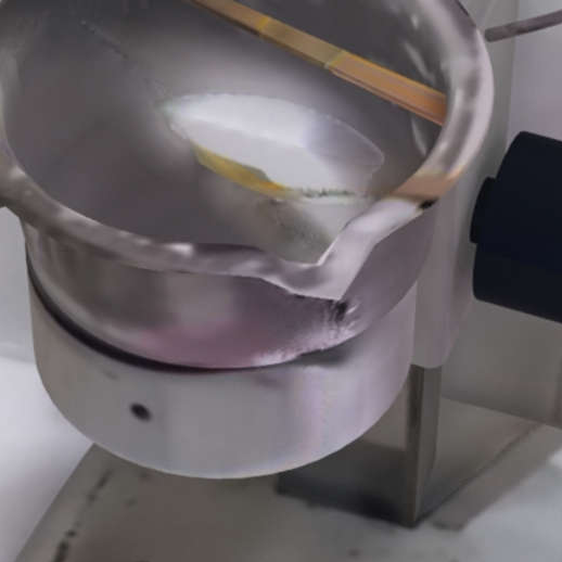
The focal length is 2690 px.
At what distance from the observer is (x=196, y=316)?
54.6 centimetres

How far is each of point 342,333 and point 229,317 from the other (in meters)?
0.03

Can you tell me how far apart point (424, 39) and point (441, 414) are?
10.61 inches

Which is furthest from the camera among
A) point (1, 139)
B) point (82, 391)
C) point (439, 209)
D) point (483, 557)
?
point (483, 557)

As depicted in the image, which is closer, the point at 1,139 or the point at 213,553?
the point at 1,139

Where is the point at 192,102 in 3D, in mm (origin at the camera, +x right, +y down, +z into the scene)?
(-20, -41, 618)

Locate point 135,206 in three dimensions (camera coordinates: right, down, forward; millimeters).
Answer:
(-33, -17, 617)

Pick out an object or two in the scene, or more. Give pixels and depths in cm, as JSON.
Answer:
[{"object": "wooden stirring stick", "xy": [436, 105], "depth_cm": 56.4}]

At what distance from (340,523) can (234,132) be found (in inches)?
8.52

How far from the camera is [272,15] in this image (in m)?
0.61

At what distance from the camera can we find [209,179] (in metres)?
0.62

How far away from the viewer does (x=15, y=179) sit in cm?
54.2

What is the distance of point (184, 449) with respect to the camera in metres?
0.58

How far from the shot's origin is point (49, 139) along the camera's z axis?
59.9 centimetres

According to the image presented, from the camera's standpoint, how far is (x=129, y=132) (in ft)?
2.02

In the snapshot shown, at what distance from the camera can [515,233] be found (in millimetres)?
688

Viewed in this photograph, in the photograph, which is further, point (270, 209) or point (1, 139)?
point (270, 209)

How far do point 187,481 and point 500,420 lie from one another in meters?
0.10
